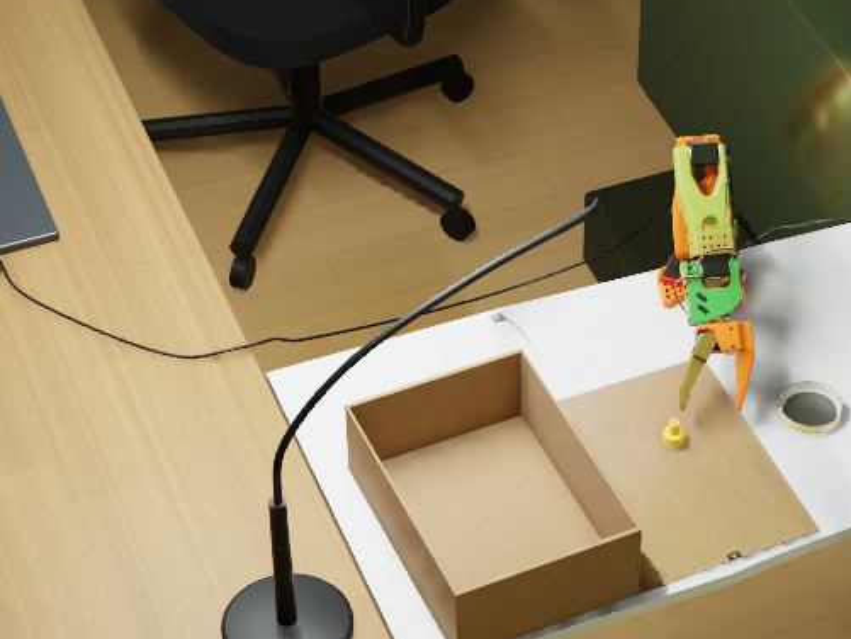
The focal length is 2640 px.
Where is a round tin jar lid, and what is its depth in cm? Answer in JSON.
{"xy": [821, 405], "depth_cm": 308.5}
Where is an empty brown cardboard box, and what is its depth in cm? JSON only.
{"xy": [593, 508], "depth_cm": 290.9}
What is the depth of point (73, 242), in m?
3.246
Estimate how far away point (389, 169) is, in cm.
435.8
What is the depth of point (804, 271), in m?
3.258
